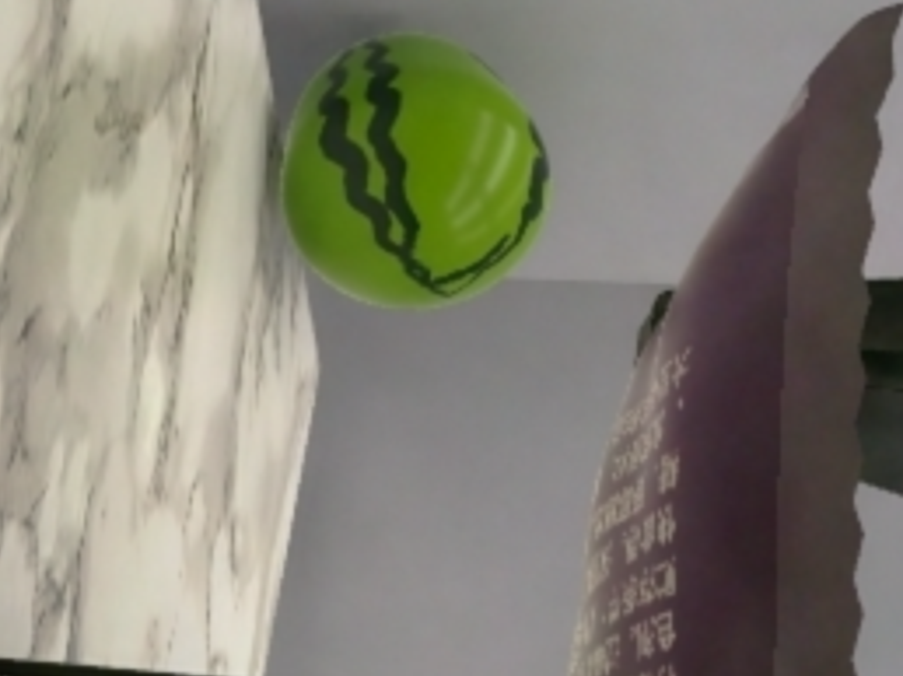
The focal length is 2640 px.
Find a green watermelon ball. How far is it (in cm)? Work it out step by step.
Pixel: (400, 201)
Edge pixels: (312, 77), (506, 272)
Size in the image = sqrt((506 - 312)^2 + (272 - 77)^2) = 275 px
Actual size: about 8.2 cm
Depth = focal length * actual size / size in the image = 2640 * 8.2 / 275 = 78.7 cm
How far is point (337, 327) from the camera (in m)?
0.91
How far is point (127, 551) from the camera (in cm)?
64.0
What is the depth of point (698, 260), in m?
0.13
